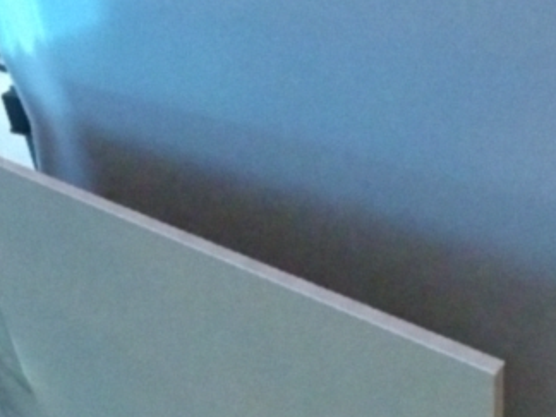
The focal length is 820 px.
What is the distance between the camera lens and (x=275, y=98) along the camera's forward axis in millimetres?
244

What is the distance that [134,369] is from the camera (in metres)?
0.314

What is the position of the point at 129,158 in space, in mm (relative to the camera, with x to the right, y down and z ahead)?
(-59, -20, 321)

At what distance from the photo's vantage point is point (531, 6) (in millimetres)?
179

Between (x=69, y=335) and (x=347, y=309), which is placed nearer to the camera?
(x=347, y=309)

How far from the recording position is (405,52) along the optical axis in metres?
0.205

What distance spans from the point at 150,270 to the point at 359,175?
7.7 cm

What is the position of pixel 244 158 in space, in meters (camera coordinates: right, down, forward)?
(-0.011, -0.016, 0.270)

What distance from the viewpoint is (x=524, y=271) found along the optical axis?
21.8cm

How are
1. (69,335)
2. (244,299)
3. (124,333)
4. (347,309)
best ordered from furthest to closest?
(69,335), (124,333), (244,299), (347,309)

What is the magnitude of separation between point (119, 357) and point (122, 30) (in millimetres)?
127

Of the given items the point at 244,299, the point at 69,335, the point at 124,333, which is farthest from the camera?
the point at 69,335

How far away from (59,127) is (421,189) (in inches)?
7.53

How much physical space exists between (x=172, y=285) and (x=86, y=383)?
12.0 centimetres

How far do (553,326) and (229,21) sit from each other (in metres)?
0.124

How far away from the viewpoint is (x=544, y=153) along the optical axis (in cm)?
19.4

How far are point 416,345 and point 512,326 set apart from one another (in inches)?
1.83

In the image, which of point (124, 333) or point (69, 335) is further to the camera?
point (69, 335)

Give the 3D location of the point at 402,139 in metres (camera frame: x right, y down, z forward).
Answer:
(0.032, -0.018, 0.219)

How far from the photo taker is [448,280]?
23.9 cm

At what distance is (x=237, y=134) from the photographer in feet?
0.867

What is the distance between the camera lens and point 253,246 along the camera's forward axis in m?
0.291
